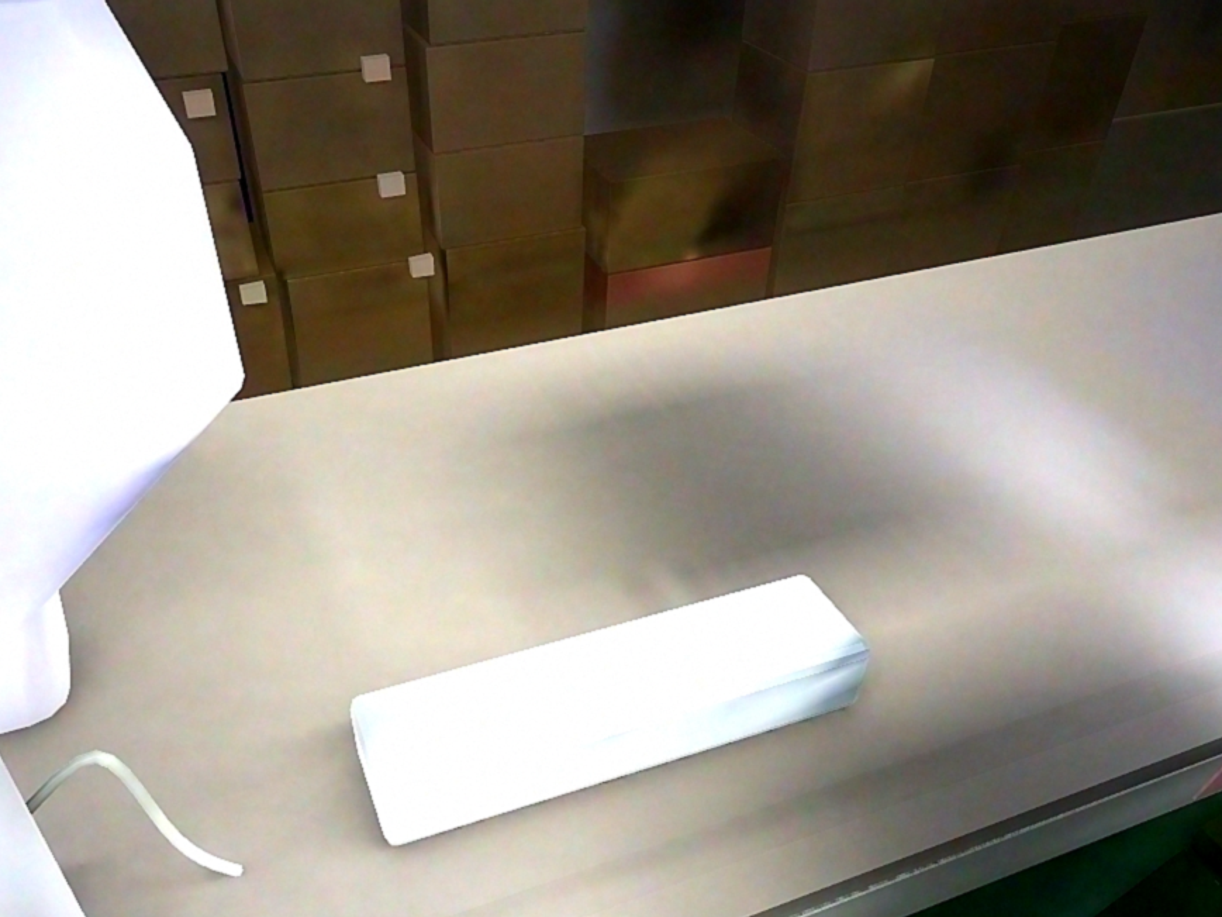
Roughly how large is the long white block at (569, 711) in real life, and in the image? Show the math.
Actual size ~ 23.9 cm
Edge pixels: (364, 774), (851, 625)
Size in pixels = sqrt((851 - 364)**2 + (774 - 625)**2) = 509 px
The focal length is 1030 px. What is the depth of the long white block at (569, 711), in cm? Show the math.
Distance from the camera = focal length * actual size / size in pixels = 1030 * 23.9 / 509 = 48.4 cm
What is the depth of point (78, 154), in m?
0.377
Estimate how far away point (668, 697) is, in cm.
46.6
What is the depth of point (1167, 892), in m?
0.974
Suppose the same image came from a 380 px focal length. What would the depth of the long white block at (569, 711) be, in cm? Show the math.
Distance from the camera = focal length * actual size / size in pixels = 380 * 23.9 / 509 = 17.8 cm
